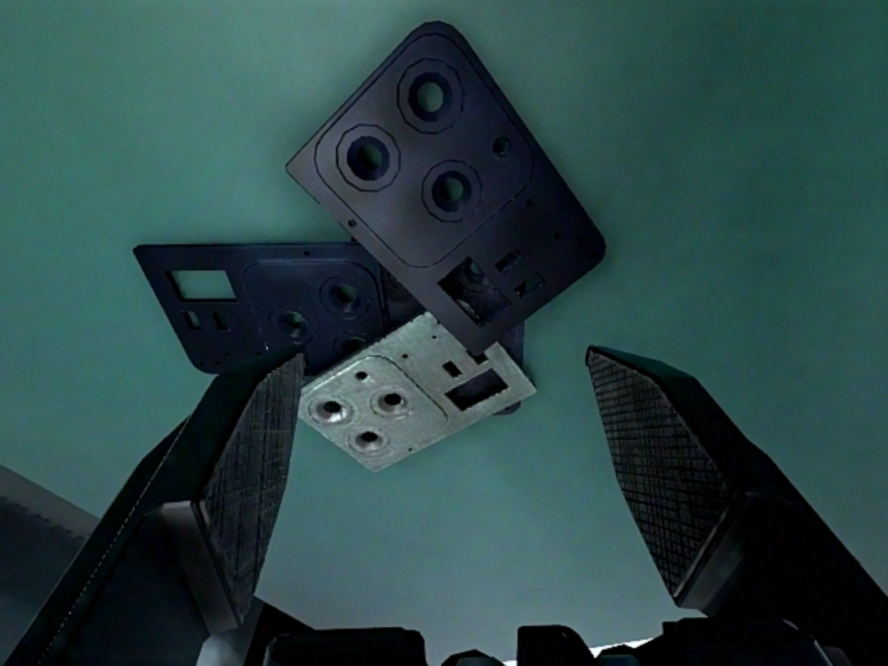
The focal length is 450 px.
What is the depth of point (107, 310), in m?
0.151
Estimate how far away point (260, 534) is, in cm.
7.4
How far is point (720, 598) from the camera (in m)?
0.069
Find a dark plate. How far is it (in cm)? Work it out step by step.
Location: (416, 157)
Edge pixels: (358, 87), (562, 291)
Apparent size = √((562 - 358)² + (291 - 87)²) = 288 px
True size ≈ 7.4 cm
Depth = focal length × true size / apparent size = 450 × 7.4 / 288 = 11.6 cm
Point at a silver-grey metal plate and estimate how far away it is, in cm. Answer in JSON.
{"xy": [418, 357], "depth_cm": 14.5}
